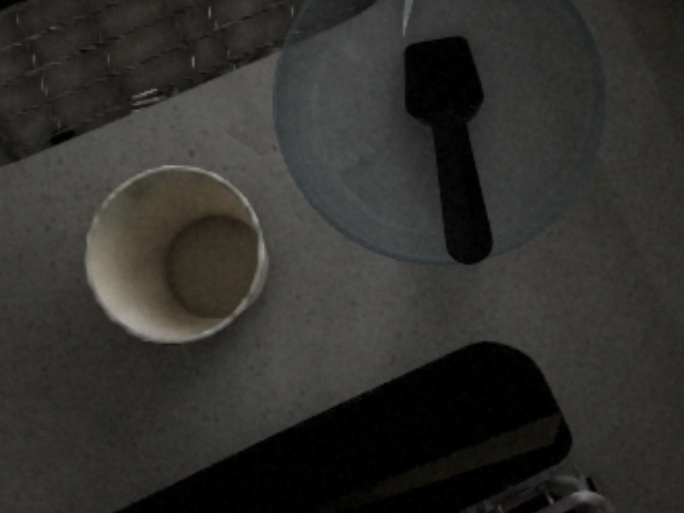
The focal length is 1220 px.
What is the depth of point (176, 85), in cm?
96.9
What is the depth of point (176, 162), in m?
0.724
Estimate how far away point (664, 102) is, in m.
0.730
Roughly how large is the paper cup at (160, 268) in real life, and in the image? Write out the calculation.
True span ≈ 8.9 cm
Edge pixels: (109, 320), (239, 190)
Span in pixels = √((239 − 109)² + (320 − 190)²) = 184 px
